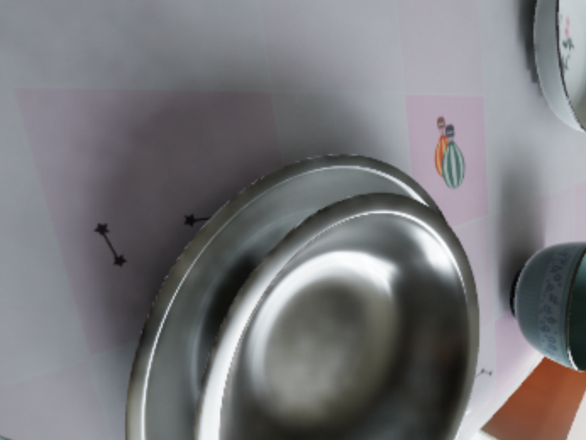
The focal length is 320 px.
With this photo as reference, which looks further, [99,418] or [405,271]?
[405,271]

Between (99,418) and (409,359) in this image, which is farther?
(409,359)

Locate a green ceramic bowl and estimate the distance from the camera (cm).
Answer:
(541, 302), 24.9 cm

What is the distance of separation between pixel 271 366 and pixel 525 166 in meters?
0.297

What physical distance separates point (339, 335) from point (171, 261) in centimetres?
10.1

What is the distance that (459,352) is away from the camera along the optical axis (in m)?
0.177

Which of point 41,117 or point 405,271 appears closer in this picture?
point 41,117

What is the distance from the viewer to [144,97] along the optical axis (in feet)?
0.418

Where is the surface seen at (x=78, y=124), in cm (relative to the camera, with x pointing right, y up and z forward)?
(-7.5, 3.3, 11.6)

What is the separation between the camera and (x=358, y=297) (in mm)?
183

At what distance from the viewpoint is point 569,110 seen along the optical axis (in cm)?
27.7

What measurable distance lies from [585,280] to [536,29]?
235 mm

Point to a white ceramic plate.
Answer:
[580,5]

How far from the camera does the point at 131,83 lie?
0.125 metres

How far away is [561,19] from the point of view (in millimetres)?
313

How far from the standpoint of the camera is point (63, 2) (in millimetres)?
114

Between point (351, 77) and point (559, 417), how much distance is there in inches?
34.45

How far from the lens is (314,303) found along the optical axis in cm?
16.7

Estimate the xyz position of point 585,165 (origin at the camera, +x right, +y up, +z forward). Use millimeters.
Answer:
(353, 64, 382)
